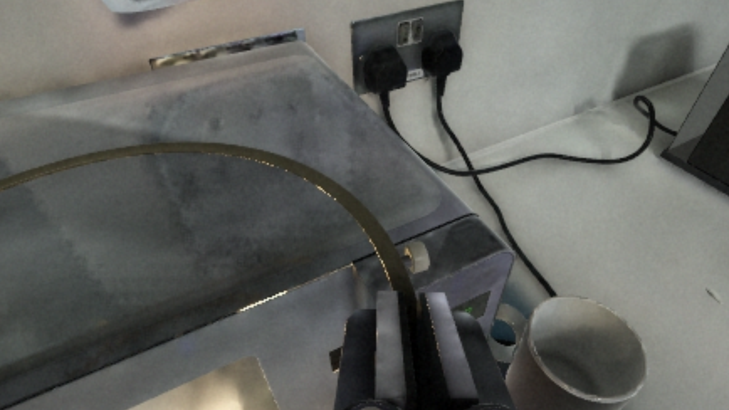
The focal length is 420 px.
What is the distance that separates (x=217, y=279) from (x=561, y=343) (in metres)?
0.347

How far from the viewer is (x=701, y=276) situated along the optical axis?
0.482 meters

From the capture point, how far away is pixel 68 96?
0.315m

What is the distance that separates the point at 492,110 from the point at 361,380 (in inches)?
23.76

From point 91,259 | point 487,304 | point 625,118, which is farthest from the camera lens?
point 625,118

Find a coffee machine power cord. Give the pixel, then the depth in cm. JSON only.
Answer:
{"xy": [387, 116], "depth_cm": 50.7}

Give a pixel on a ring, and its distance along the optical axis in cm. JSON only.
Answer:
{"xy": [388, 256], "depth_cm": 12.4}

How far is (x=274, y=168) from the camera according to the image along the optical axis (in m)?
0.242

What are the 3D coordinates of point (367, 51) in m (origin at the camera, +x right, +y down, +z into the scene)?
(0.003, -0.171, 0.456)

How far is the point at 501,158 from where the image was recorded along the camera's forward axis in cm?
65.4

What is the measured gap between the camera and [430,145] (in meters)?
0.604

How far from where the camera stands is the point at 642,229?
538 millimetres

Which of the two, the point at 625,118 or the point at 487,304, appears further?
the point at 625,118

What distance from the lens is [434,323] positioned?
0.088 meters

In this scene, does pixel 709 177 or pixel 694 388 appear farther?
pixel 709 177

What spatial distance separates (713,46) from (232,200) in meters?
1.025

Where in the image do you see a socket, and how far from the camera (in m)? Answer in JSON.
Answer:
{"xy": [378, 31], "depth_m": 0.447}

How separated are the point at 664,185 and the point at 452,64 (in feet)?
1.240

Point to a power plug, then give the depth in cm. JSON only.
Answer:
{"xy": [392, 66], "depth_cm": 45.4}

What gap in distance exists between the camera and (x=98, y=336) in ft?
0.555

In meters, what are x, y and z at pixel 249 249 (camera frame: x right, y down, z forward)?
(-0.054, 0.021, 0.198)
